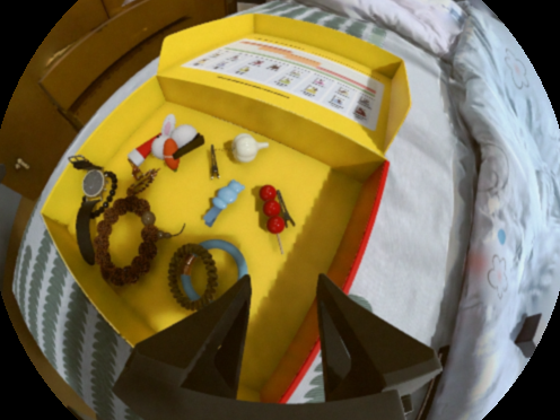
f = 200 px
Prompt: Where along the depth axis is the brown beaded bracelet at [123, 274], counting from the camera (millimetres)? Return JSON.
Response: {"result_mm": 147}

Prompt: I want to know how far the black bead bracelet at [112, 193] is from the camera. Report lengths in millimetres. Return JSON.
Response: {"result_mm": 190}

Prompt: Can you measure the brown beaded bracelet at [123, 274] to the spot at pixel [307, 295] (millimetres)? Return JSON.
Response: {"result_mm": 182}

Prompt: What's the as-the-crow-flies distance from the red candied fruit hair clip at [270, 195] to the black strap wristwatch at [95, 182] (millimetres)? Return JSON.
Response: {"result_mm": 235}

Prompt: the depth at the red candied fruit hair clip at [270, 195] (millimetres)? Return JSON.
Response: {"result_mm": 195}

